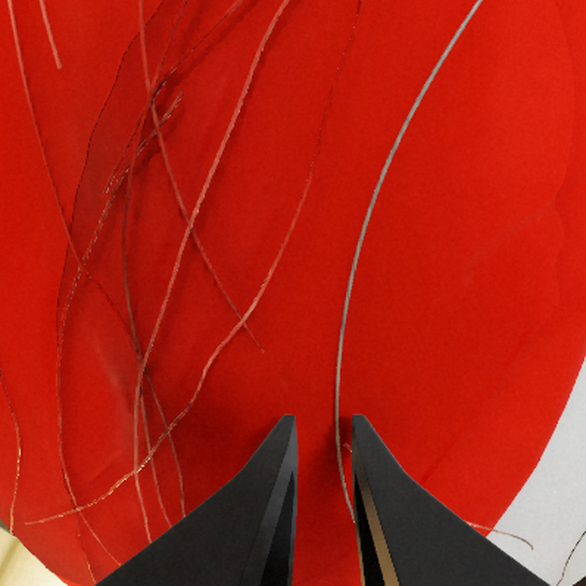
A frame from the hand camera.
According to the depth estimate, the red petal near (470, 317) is 104mm from the camera.
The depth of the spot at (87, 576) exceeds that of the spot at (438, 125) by 106mm.
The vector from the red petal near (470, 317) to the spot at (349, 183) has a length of 47mm.
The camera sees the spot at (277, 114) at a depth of 87mm.
